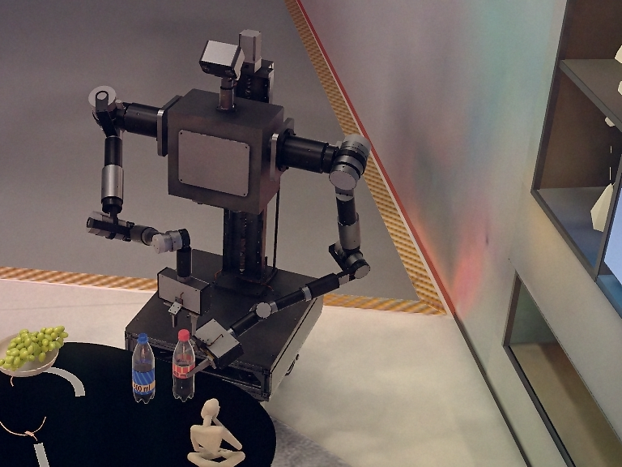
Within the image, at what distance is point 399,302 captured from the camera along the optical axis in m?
4.361

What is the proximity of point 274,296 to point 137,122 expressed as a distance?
2.606 ft

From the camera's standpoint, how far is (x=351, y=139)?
3.134 metres

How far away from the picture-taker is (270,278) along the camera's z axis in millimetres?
3727

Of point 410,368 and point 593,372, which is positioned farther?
point 410,368

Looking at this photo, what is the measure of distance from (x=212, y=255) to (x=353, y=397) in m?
0.713

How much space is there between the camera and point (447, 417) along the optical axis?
3766mm

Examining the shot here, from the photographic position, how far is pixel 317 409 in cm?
376.0

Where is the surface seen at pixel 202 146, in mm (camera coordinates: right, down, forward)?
(-320, -255, 3157)

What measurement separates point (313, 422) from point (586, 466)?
3.096 feet

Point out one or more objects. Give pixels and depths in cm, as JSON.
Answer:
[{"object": "bottle", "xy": [185, 366], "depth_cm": 308.0}, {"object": "beige figurine", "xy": [212, 438], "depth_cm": 280.9}]

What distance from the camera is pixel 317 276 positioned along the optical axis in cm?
448.8

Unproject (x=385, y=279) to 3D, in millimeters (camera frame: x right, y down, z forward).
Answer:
(313, 191, 4500)

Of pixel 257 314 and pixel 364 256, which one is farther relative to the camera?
pixel 364 256

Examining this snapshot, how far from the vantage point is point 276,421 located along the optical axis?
3.683 meters

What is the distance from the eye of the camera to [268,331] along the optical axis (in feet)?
11.442

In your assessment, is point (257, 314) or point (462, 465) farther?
point (462, 465)

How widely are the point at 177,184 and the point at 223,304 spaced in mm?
529
